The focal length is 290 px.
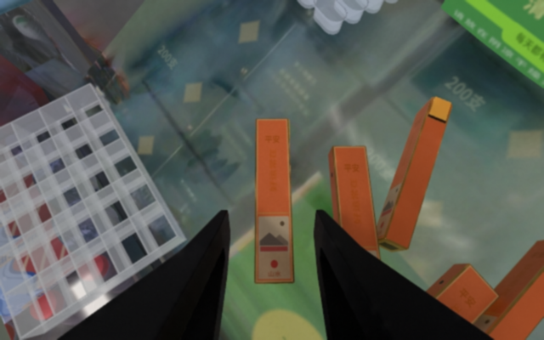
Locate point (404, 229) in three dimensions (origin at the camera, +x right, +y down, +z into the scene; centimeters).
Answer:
(5.8, 2.6, 12.6)

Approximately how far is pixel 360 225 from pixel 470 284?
52mm

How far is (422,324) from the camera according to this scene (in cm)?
5.2

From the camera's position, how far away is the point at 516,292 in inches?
4.77

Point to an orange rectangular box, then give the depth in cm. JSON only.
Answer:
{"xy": [269, 226], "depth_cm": 13.2}

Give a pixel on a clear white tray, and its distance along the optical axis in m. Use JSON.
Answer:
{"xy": [53, 287], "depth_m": 0.124}

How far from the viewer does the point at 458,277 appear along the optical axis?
4.96 inches

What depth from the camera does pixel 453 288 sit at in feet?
0.41

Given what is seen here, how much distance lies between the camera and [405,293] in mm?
61

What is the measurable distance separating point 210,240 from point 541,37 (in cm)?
20.6

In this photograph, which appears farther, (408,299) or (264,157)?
(264,157)

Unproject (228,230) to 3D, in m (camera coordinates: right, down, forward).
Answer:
(-0.017, 0.024, 0.114)

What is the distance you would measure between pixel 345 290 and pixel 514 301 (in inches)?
3.70

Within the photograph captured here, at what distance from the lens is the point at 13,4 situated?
0.18m

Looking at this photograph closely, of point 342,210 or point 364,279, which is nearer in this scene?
point 364,279

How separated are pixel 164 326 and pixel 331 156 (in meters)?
0.11

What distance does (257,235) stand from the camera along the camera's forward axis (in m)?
0.13

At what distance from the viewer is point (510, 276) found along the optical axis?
0.13 metres

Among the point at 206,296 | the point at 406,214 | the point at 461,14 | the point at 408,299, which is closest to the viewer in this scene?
the point at 408,299
